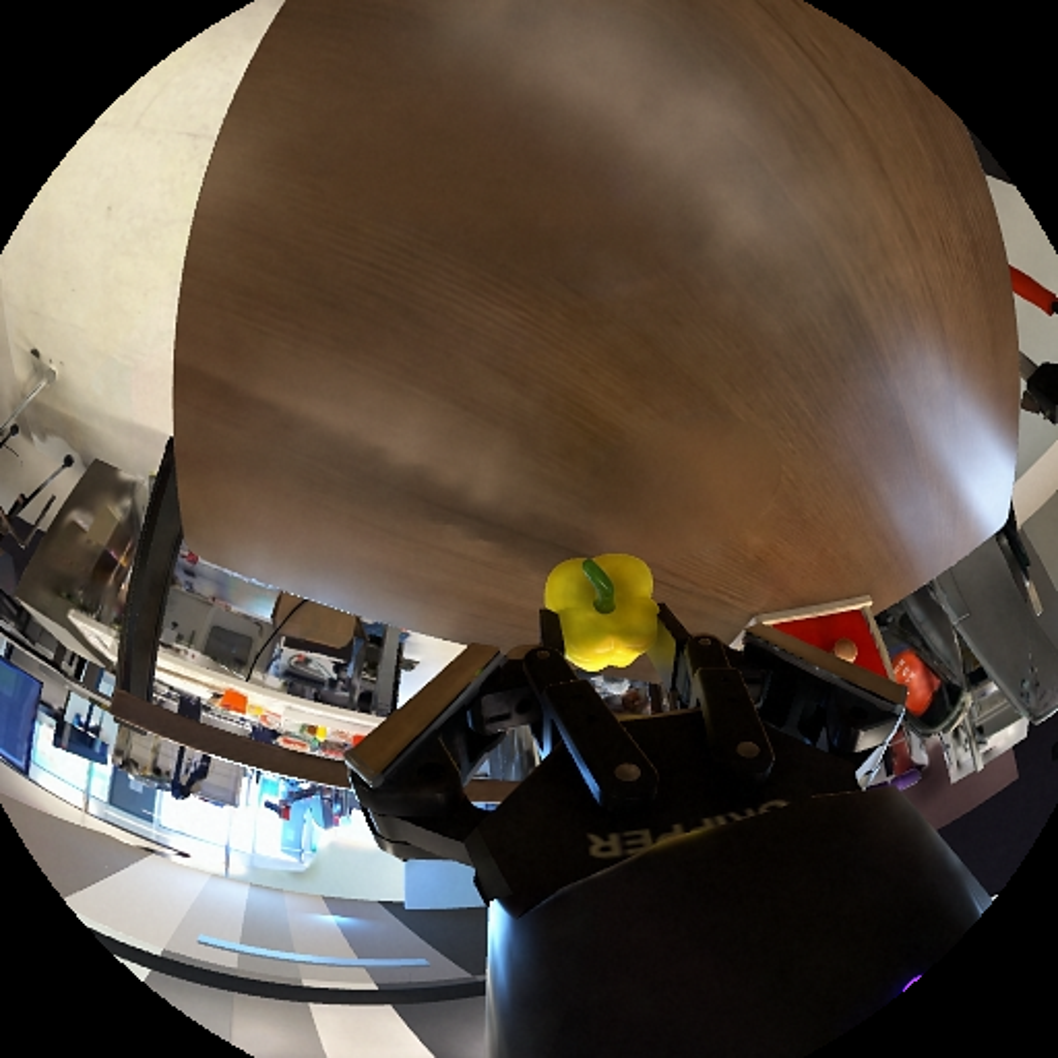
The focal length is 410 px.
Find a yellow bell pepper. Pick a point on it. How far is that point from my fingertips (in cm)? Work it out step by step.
Where the fingertips would meet: at (601, 625), depth: about 16.7 cm
Yellow bell pepper: at (614, 614), depth: about 15.2 cm
Forward = object depth - fingertip depth = 15.2 - 16.7 = -1.5 cm
Right of the fingertips: about 0.2 cm
Down from the fingertips: about -0.8 cm
Distance = sqrt(forward^2 + right^2 + down^2) = sqrt((-1.5)^2 + 0.2^2 + (-0.8)^2) = 1.7 cm
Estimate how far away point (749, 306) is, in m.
0.12
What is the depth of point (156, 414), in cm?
85.7
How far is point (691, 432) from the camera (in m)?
0.16
